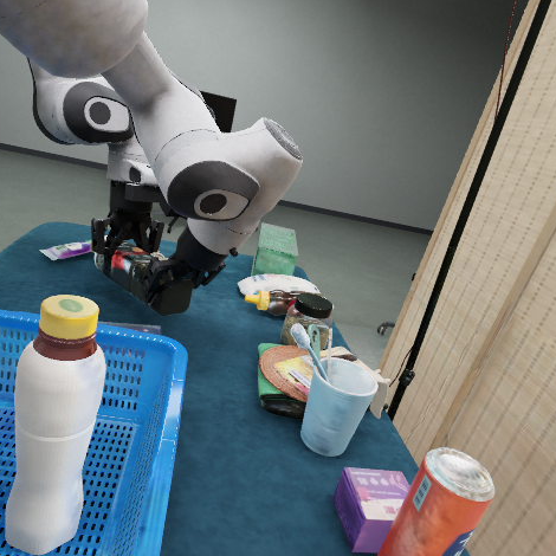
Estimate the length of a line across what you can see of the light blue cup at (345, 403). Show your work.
True size ≈ 12.1 cm
Edge pixels: (332, 456), (355, 363)
Size in the image = √((355 − 332)² + (456 − 363)²) = 96 px
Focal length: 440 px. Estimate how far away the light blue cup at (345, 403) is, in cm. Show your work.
Distance = focal length × true size ÷ size in the image = 440 × 12.1 ÷ 96 = 55.5 cm
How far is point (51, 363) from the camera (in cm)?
30.8
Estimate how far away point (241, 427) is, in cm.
57.2
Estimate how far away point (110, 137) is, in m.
0.684
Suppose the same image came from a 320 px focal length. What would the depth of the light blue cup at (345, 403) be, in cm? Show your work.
Distance = focal length × true size ÷ size in the image = 320 × 12.1 ÷ 96 = 40.3 cm
